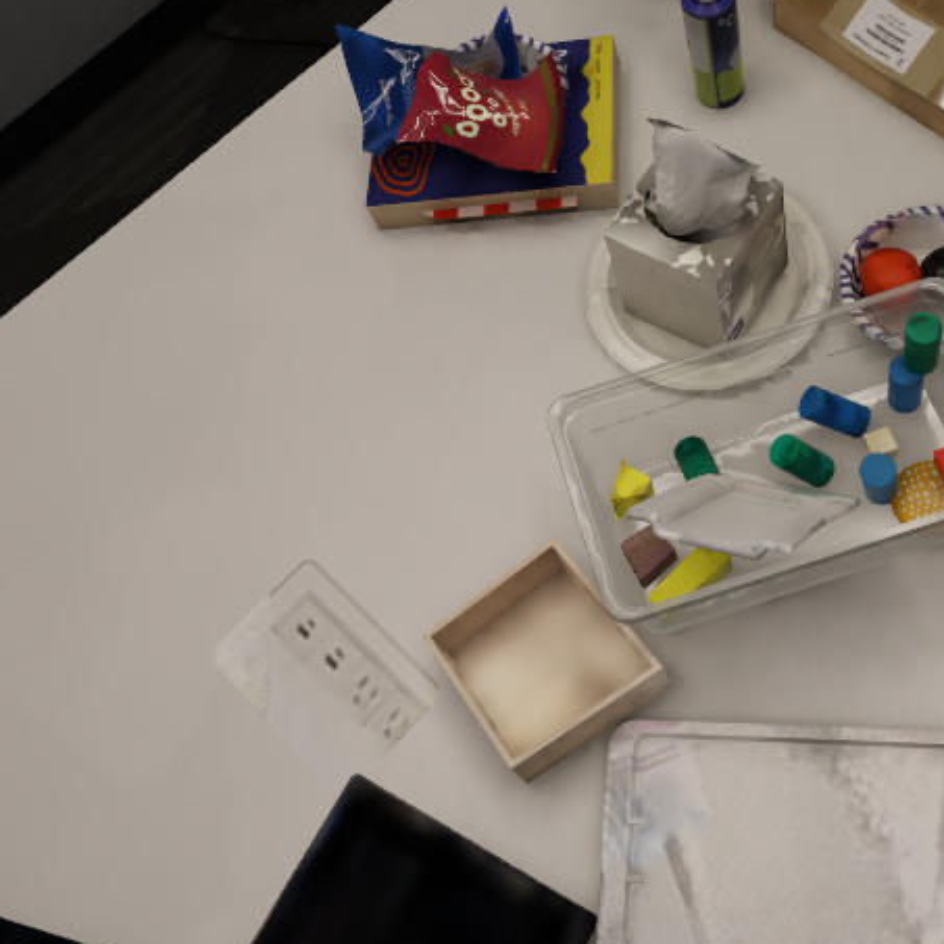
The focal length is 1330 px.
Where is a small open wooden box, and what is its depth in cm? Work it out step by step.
Location: (534, 655)
Opposite edges: (494, 582), (598, 735)
Apparent span = √((598 - 494)² + (735 - 582)²) = 185 px
True span ≈ 14.2 cm
Distance from the camera = focal length × true span / apparent span = 1330 × 14.2 / 185 = 102.1 cm
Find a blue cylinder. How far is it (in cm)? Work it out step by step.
Location: (855, 413)
Opposite edges: (800, 398), (868, 426)
Apparent span = √((868 - 800)² + (426 - 398)²) = 74 px
True span ≈ 6.1 cm
Distance from the camera = focal length × true span / apparent span = 1330 × 6.1 / 74 = 109.6 cm
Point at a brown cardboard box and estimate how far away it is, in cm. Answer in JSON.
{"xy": [909, 42], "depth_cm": 125.2}
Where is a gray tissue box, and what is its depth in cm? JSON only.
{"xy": [711, 269], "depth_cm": 107.7}
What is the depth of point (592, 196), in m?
1.27
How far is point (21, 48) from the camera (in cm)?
239.6
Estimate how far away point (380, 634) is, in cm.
111.1
